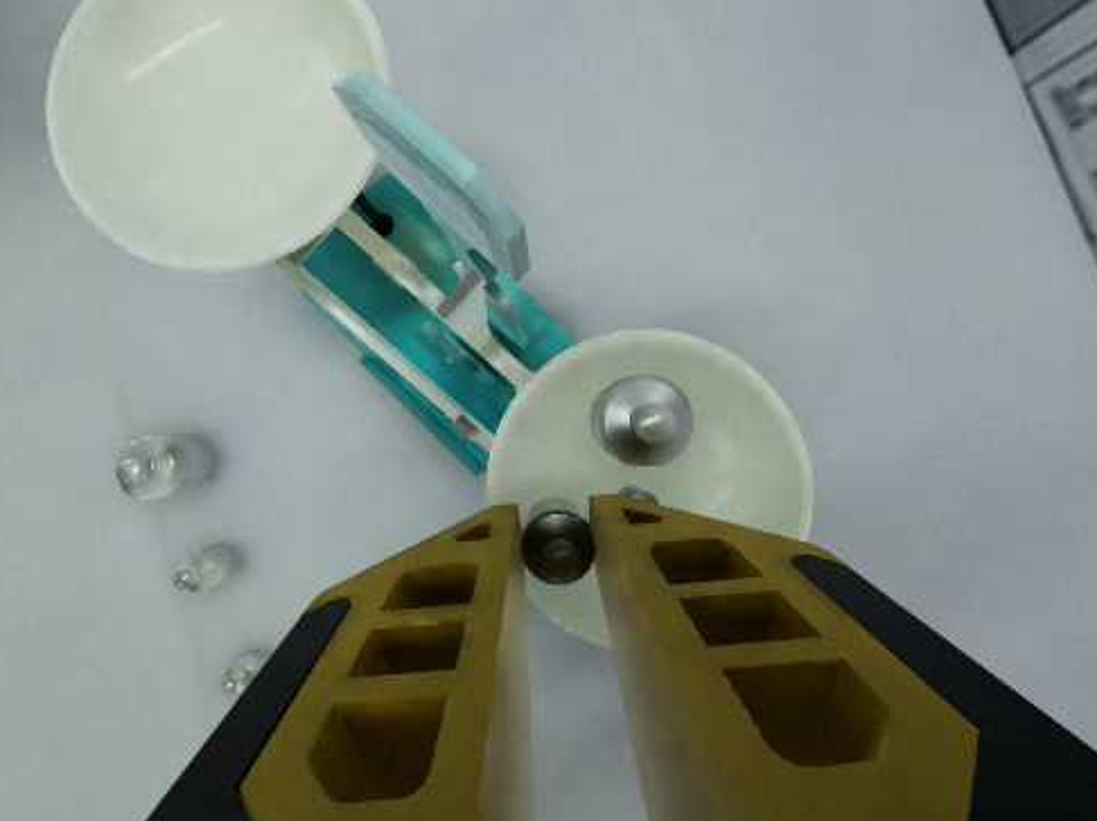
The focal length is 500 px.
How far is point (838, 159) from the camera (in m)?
0.194
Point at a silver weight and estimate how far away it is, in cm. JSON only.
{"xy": [181, 463], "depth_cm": 18.2}
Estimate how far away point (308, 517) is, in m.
0.198
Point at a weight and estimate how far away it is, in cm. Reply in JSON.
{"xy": [192, 574], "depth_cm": 18.0}
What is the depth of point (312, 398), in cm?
20.0
